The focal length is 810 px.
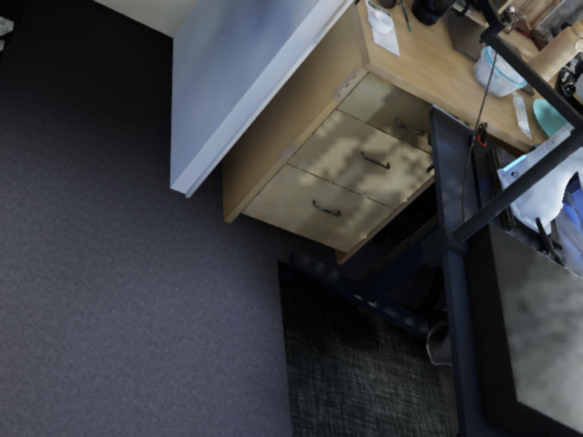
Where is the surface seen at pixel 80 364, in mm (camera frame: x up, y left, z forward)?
(-359, 517, 1994)

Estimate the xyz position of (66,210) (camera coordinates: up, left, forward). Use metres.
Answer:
(0.022, 0.624, 2.260)

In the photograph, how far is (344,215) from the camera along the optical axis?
264.0cm

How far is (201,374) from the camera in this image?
2.194 metres

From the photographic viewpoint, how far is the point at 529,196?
2051 millimetres

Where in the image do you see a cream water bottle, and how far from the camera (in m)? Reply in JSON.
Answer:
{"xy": [548, 57], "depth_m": 2.733}

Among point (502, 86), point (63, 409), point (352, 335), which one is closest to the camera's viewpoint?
point (63, 409)

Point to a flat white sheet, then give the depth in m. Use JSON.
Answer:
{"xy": [393, 46], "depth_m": 2.278}

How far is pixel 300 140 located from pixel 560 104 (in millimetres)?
917

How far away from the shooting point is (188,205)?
2562 millimetres

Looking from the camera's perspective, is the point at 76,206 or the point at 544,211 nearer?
the point at 544,211

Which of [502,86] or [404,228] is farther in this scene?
[404,228]

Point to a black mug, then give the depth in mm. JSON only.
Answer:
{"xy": [433, 11], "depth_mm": 2474}

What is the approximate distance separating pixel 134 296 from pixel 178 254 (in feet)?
0.785

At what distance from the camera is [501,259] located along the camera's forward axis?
176.6 centimetres

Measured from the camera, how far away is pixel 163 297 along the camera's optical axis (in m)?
2.277

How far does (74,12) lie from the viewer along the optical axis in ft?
9.210

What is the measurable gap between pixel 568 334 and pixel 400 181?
912 millimetres

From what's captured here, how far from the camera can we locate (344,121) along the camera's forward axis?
7.637ft

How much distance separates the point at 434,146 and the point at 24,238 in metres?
1.097
